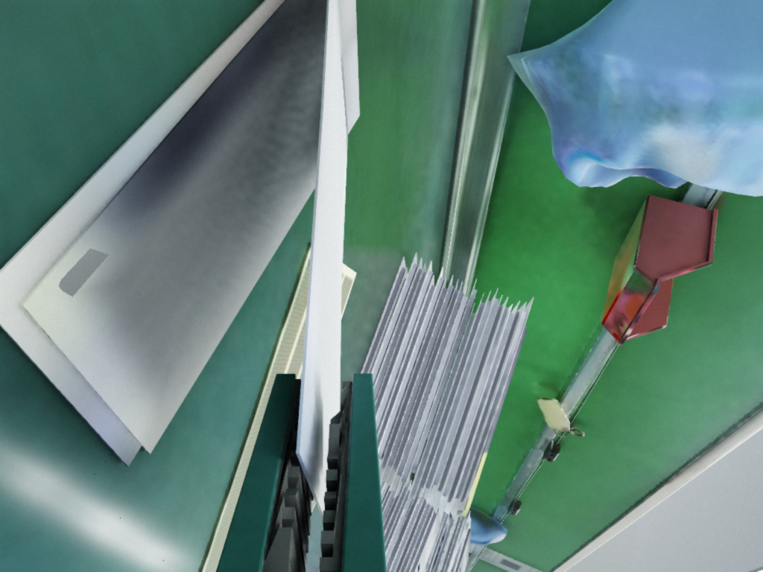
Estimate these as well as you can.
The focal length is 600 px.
the thin rectangular sheet near (245, 192) lateral position vs fingertips (centimetres): left: 3.4
the thin rectangular sheet near (245, 192) axial distance ahead of gripper (centimetres): 9.3
